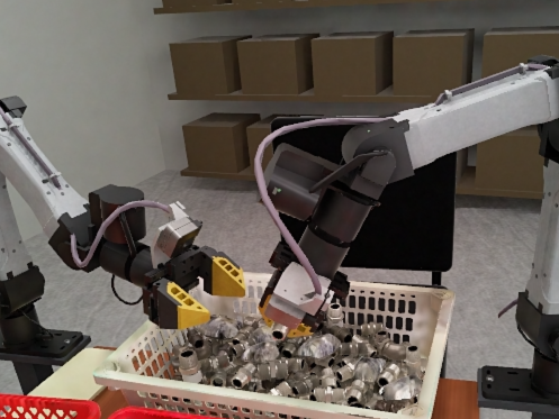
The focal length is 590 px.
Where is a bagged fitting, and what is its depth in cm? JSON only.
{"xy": [312, 348], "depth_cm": 89.5}
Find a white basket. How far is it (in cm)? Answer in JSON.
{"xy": [435, 338], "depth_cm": 80.7}
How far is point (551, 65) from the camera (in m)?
0.696
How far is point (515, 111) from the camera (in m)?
0.653
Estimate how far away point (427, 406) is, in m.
0.682
